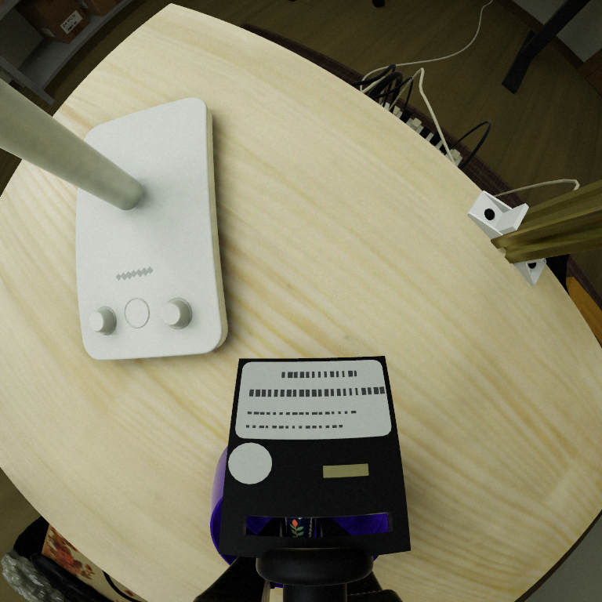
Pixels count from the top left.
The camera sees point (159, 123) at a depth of 134mm.
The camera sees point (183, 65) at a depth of 148mm.
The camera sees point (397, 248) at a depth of 150mm.
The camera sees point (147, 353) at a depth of 135mm.
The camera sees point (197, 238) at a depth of 135mm.
